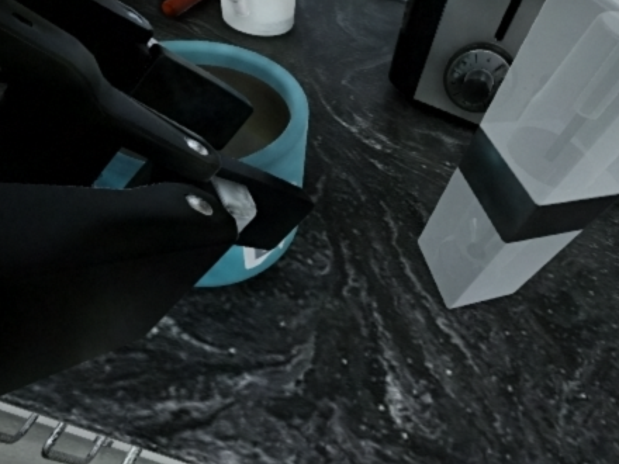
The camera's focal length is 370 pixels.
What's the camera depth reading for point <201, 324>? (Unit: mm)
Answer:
187 mm
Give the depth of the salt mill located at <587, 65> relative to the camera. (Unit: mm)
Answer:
92 mm
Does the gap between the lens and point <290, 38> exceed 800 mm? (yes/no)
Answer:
No
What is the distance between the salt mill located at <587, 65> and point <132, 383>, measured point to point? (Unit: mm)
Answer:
202 mm
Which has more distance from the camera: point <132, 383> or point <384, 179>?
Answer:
Point <384, 179>
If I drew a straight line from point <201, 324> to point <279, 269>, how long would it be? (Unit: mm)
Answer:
44 mm
